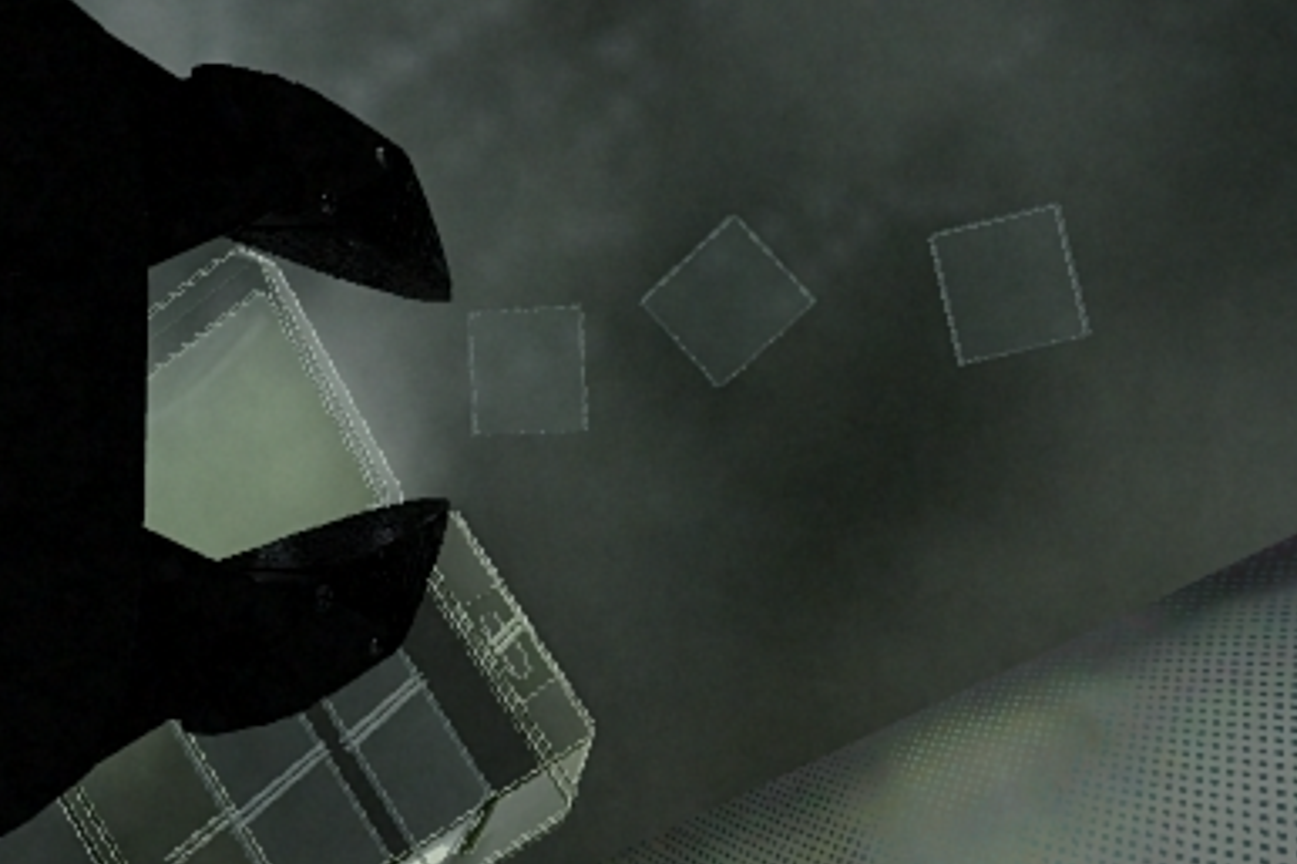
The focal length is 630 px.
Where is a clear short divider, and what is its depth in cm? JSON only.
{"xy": [539, 361], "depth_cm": 25.6}
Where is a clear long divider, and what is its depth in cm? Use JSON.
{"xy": [260, 801], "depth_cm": 23.1}
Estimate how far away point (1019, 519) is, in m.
0.239
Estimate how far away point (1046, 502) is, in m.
0.238
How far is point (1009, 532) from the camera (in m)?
0.239
